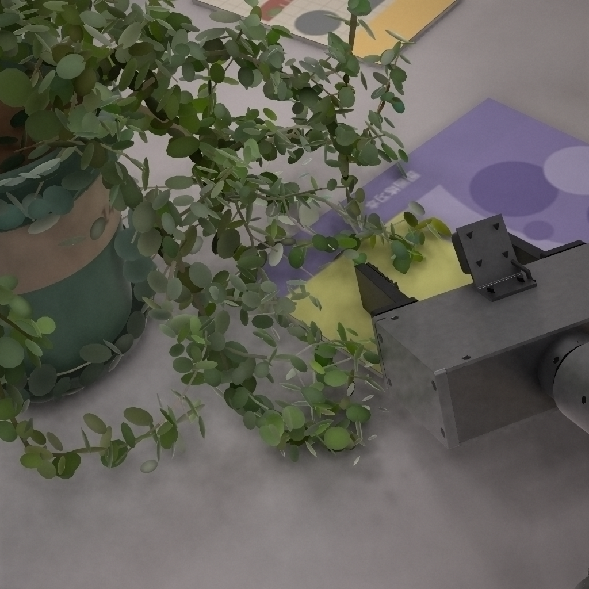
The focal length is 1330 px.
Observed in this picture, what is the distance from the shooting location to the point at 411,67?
1008 mm

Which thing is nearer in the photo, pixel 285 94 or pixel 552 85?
pixel 285 94

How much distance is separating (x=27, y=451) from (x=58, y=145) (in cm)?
15.4

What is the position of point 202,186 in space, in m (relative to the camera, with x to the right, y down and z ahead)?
(-0.053, -0.062, 0.768)

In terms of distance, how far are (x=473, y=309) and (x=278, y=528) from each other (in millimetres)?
155

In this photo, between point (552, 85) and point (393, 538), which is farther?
point (552, 85)

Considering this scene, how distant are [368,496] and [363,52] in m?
0.42

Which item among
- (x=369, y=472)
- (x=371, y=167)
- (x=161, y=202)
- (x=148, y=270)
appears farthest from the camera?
(x=371, y=167)

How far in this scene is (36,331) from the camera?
23.83 inches

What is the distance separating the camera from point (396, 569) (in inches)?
26.73

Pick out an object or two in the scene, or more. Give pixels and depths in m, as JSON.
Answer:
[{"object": "green potted plant", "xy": [49, 97], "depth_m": 0.660}]

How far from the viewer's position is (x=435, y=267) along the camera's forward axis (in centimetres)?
83.5

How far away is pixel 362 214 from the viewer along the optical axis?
83.5 cm

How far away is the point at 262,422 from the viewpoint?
709mm

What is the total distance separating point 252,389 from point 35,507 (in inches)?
5.31

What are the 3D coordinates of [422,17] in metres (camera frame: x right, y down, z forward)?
(0.101, -0.219, 1.049)

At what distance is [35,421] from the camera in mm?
772

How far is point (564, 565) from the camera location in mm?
673
